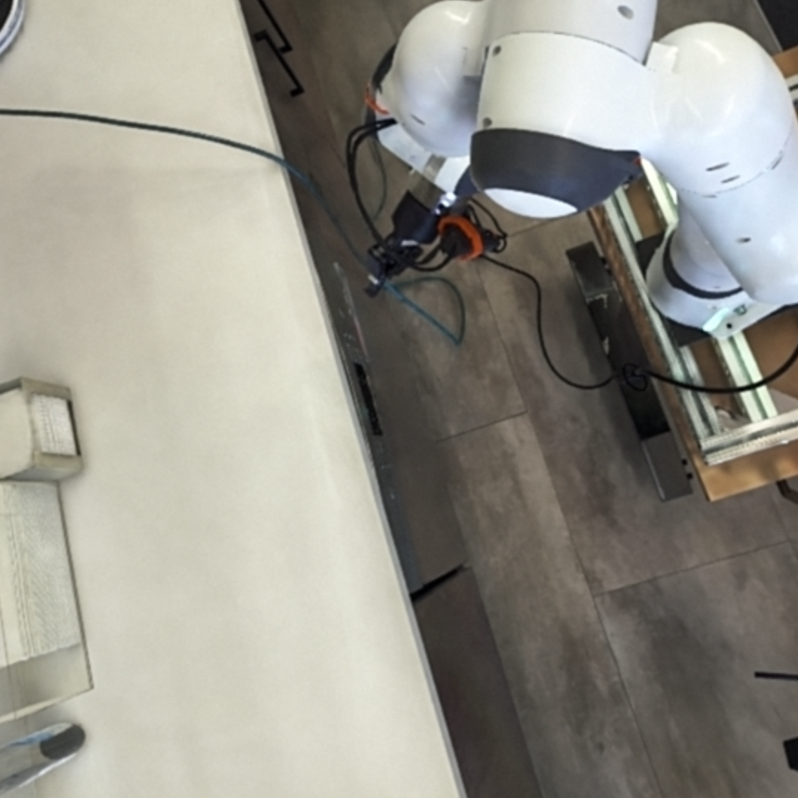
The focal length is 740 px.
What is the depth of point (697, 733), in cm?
162.7
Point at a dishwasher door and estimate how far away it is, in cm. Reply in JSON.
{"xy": [409, 488], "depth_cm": 129.9}
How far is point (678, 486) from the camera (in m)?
1.625
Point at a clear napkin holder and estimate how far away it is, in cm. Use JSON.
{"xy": [17, 571], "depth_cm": 99.7}
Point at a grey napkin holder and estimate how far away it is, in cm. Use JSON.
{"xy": [63, 467], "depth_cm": 108.6}
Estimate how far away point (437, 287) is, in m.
1.973
